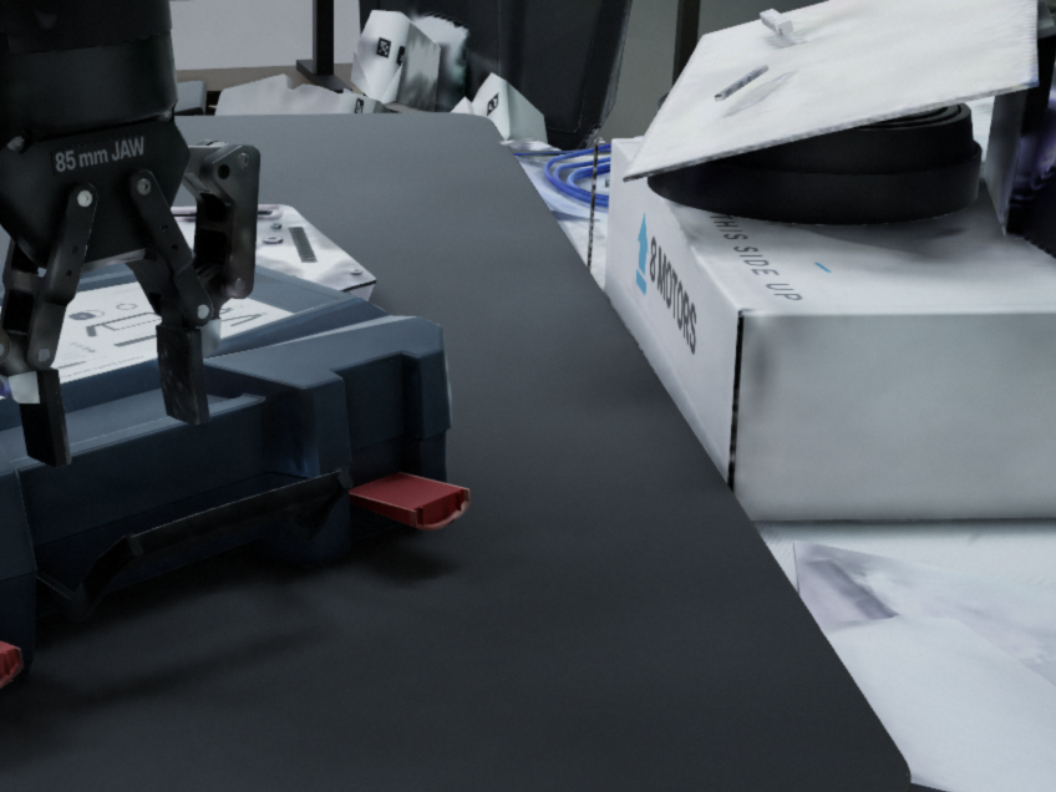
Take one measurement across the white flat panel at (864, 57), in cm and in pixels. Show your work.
Physical size: about 21.3 cm
Edges: (662, 104), (1037, 17)
Size in pixels = sqrt((1037 - 662)^2 + (104 - 17)^2) = 385 px
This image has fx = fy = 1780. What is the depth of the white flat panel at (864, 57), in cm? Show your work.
Distance from the camera = focal length * physical size / size in pixels = 1780 * 21.3 / 385 = 98.5 cm
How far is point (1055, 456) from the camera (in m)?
0.911
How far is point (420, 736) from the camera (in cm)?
67.9
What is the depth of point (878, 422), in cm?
90.3
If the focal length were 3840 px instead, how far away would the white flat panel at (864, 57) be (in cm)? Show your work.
Distance from the camera = focal length * physical size / size in pixels = 3840 * 21.3 / 385 = 212.4 cm
